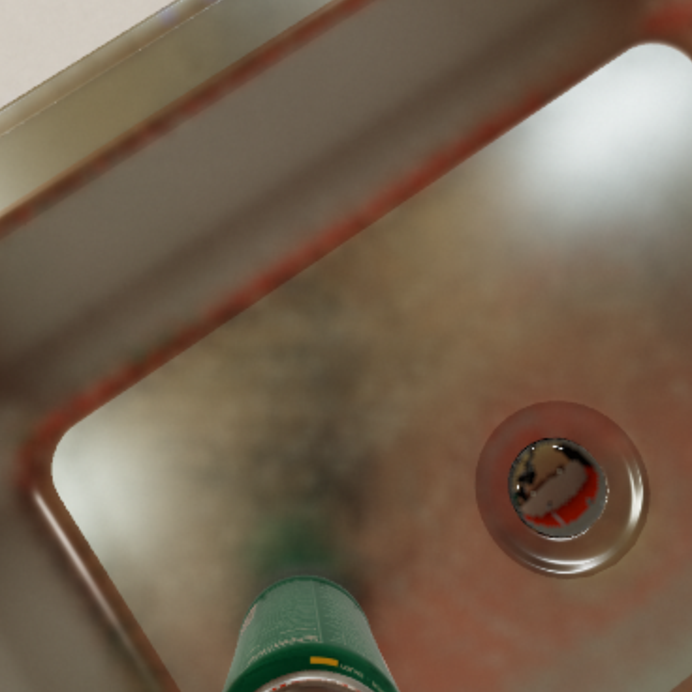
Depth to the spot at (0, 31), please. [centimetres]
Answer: 15.8 centimeters
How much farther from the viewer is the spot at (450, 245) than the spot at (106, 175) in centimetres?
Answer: 11.4 centimeters
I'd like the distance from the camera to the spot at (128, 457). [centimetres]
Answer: 24.3 centimeters
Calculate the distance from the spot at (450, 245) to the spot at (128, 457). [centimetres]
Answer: 17.5 centimeters
